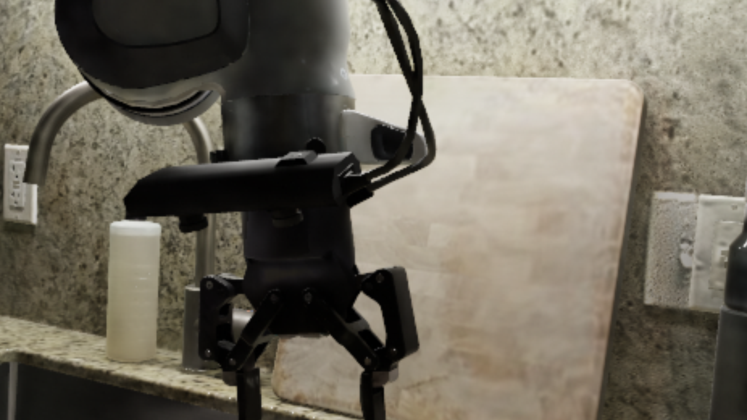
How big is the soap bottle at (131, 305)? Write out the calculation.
Actual size ≈ 17.8 cm
Edges: (130, 361), (135, 221)
Size in the image = √((135 − 130)² + (361 − 221)²) = 140 px
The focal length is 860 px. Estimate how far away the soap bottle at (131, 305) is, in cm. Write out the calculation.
Depth = focal length × actual size ÷ size in the image = 860 × 17.8 ÷ 140 = 109.3 cm
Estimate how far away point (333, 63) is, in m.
0.551
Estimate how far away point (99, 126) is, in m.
1.215
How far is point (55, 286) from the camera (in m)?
1.271
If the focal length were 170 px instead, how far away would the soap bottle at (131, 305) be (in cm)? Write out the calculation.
Depth = focal length × actual size ÷ size in the image = 170 × 17.8 ÷ 140 = 21.6 cm
